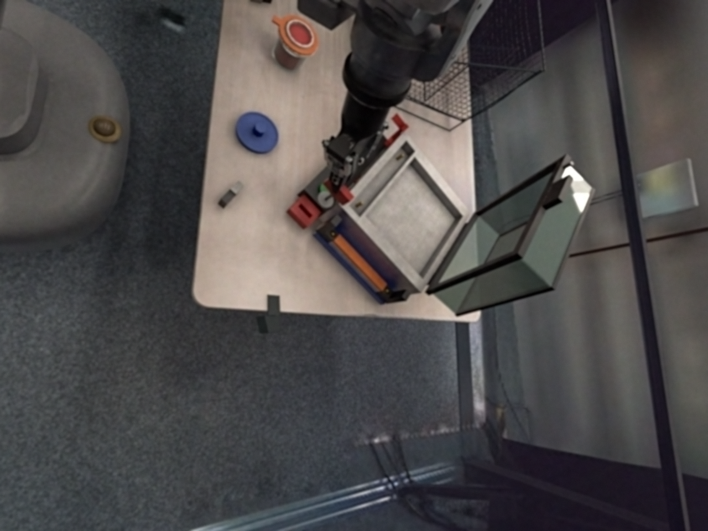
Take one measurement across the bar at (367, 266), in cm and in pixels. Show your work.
Actual size ≈ 18.9 cm
Opposite edges: (325, 221), (400, 301)
Size in the image = √((400 - 325)² + (301 - 221)²) = 110 px
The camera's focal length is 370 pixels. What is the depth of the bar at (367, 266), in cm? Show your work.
Distance = focal length × actual size / size in the image = 370 × 18.9 / 110 = 63.6 cm
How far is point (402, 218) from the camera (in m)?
0.677
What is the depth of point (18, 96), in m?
0.716
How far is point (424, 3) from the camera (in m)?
0.203
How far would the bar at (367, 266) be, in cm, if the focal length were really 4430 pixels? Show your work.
Distance = focal length × actual size / size in the image = 4430 × 18.9 / 110 = 761.2 cm
